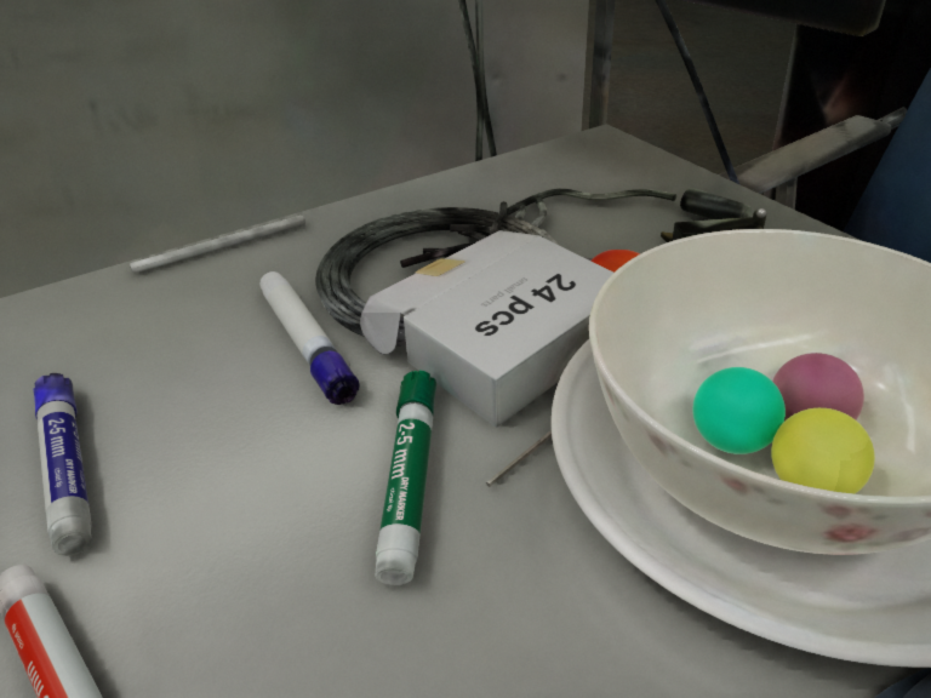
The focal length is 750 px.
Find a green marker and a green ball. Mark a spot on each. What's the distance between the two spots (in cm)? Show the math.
Green marker: pixel (403, 468), depth ~ 33.9 cm
Green ball: pixel (735, 406), depth ~ 32.3 cm
Difference across the image ~ 14.7 cm
Depth difference = 33.9 - 32.3 = 1.6 cm
Total distance = sqrt(difference across the image**2 + depth difference**2) = sqrt(14.7**2 + 1.6**2) = 14.8 cm
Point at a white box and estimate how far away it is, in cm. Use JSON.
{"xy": [508, 304], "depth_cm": 41.3}
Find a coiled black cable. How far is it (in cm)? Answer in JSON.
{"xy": [390, 228], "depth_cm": 53.3}
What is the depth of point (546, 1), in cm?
124.8
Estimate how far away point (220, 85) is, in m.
1.041
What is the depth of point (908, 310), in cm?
35.5
